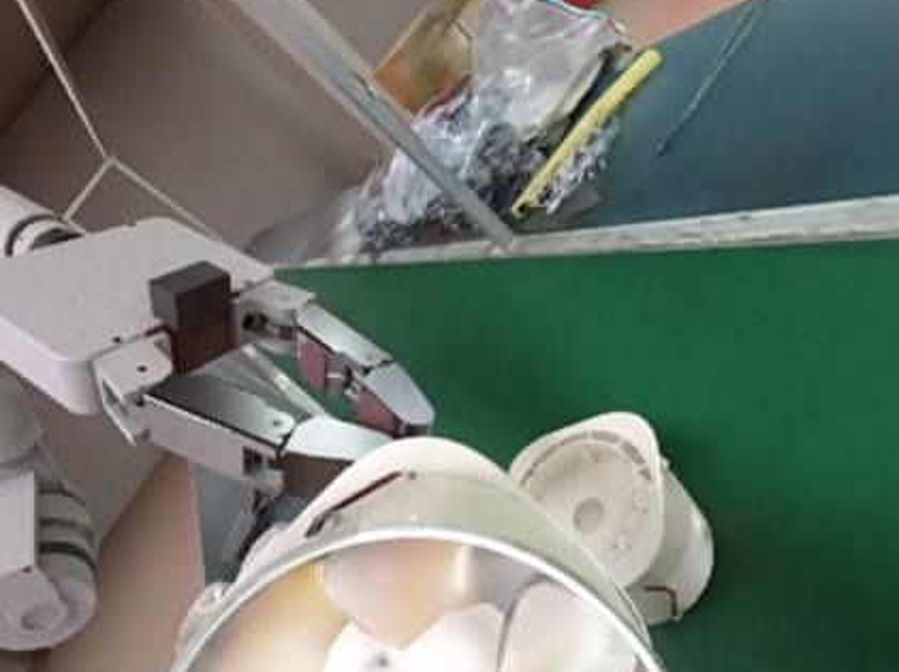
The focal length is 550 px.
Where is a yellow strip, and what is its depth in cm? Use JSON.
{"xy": [626, 77], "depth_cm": 91.3}
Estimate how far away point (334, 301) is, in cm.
165.6
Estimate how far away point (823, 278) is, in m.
0.466
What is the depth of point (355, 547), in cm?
12.1
